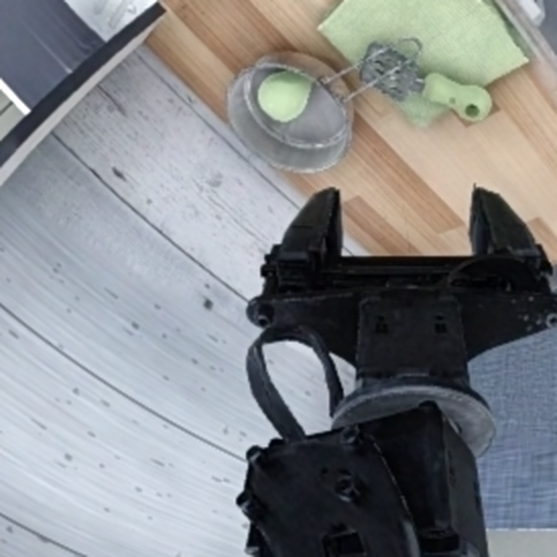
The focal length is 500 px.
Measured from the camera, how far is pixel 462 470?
0.100m

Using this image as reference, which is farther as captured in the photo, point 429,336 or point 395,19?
point 395,19

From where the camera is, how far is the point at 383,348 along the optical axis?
12.7 cm

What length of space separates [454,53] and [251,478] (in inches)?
10.80

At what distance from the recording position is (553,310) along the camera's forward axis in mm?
137

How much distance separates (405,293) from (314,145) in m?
0.272

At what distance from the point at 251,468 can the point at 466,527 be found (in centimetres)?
4.7

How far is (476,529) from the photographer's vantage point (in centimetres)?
9.2

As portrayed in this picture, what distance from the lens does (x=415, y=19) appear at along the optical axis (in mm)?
264

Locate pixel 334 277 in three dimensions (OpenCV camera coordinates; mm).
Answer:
(18, 0, 166)

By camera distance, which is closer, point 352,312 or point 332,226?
point 352,312

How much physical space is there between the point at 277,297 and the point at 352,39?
21.4 cm

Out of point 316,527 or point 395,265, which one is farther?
point 395,265

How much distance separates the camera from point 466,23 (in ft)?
0.831

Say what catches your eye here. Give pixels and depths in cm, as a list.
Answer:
- silver metal pan [301, 143]: 39.4 cm
- light green fruit [283, 102]: 32.6 cm

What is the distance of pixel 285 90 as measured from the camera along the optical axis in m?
0.323

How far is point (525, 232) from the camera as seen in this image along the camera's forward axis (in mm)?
153

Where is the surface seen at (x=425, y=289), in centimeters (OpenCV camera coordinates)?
(4.3, 0.4, 14.2)
